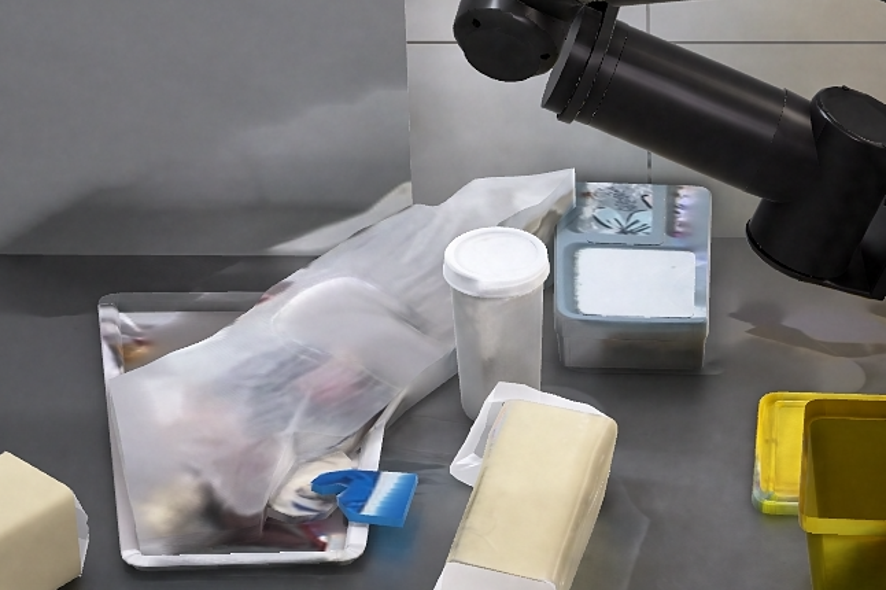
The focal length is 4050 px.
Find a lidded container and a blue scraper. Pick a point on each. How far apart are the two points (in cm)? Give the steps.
Lidded container: pixel (634, 238), depth ≈ 331.8 cm
Blue scraper: pixel (377, 501), depth ≈ 306.2 cm
Offset in the image plane ≈ 28.9 cm
Depth offset = 331.8 − 306.2 = 25.6 cm
Straight-line distance = √(offset in the image plane² + depth offset²) = √(28.9² + 25.6²) = 38.6 cm
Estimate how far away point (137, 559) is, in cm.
303.0
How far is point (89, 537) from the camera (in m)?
3.080
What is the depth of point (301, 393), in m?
3.165
